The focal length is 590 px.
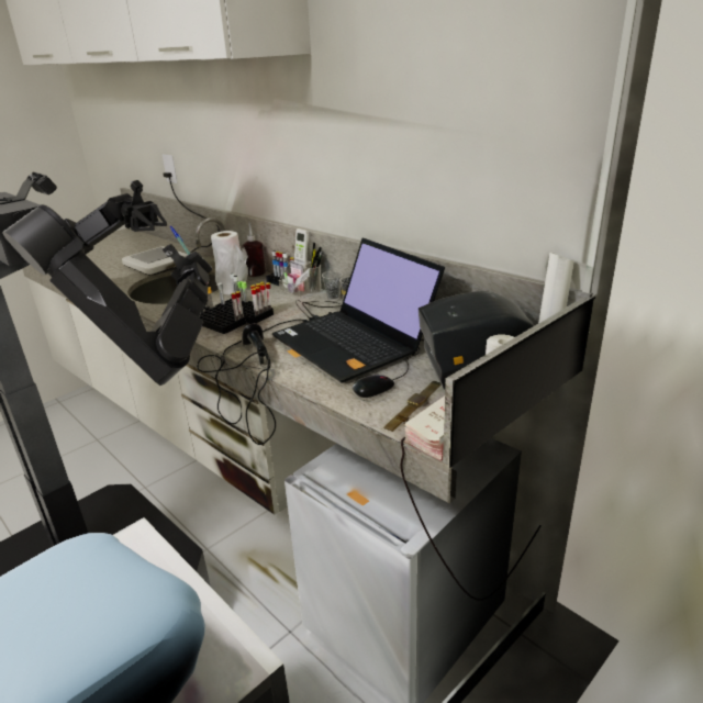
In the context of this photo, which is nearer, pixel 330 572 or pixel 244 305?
pixel 330 572

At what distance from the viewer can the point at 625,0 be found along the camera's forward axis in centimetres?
115.1

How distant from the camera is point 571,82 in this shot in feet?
4.184

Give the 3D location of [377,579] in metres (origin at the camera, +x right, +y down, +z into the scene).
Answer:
(0.064, 0.570, 1.463)

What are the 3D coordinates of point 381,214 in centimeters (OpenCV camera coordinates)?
(9.2, -41.7, 178.6)

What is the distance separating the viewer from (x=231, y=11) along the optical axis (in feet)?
4.967

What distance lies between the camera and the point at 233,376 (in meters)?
1.660

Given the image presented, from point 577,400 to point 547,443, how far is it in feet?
0.599

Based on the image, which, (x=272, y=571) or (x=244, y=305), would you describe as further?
(x=272, y=571)

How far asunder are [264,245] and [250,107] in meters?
0.484

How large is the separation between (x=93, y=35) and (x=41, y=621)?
1873 mm

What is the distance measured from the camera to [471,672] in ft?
5.472

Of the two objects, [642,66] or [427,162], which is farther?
[427,162]

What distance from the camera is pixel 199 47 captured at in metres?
1.604

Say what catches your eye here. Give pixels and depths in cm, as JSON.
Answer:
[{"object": "fridge", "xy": [360, 598], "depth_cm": 155.4}, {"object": "clear desk organiser", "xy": [312, 281], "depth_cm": 202.2}, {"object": "black laptop", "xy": [350, 348], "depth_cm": 162.8}, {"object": "black tube rack", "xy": [220, 320], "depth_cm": 182.6}, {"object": "drawer", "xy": [238, 472], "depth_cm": 189.0}]

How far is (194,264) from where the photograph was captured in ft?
5.361

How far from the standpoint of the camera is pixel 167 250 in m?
1.617

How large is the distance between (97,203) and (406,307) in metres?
2.202
